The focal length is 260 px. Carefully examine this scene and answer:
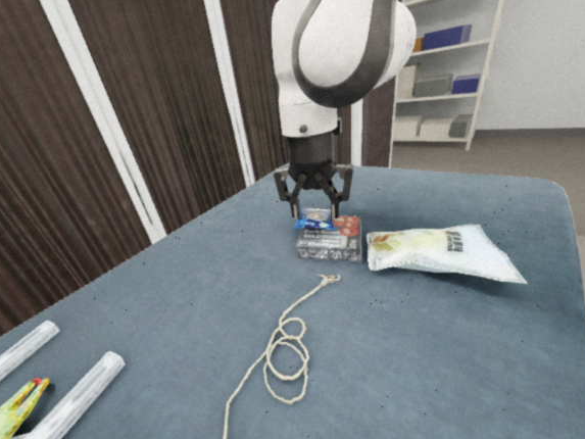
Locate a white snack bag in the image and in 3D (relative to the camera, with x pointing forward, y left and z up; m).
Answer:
[478, 253], at (0.400, -0.249, -0.047)

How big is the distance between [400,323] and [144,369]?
1.144 feet

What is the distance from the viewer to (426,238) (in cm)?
43.4

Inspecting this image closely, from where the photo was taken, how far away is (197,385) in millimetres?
300

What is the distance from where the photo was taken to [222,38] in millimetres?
1068

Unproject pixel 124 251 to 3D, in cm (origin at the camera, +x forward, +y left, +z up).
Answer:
(88.5, 64.8, -12.3)

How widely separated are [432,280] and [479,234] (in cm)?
10.0

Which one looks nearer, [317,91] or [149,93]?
[317,91]

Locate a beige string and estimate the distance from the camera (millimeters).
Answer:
(304, 367), 309 millimeters

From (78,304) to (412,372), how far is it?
21.66 inches

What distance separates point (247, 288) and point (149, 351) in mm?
173

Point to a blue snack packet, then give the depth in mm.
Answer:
(321, 221), 493 mm

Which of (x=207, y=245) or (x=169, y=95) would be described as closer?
(x=207, y=245)

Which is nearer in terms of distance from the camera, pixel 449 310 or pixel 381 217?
pixel 449 310

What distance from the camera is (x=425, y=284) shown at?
0.421m

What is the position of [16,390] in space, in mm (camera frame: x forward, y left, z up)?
(296, 381, -236)

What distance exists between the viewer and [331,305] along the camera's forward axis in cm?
39.5

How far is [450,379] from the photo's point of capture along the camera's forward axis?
0.303 meters

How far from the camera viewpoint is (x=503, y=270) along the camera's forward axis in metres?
0.382

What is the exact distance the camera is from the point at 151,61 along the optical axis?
839 mm
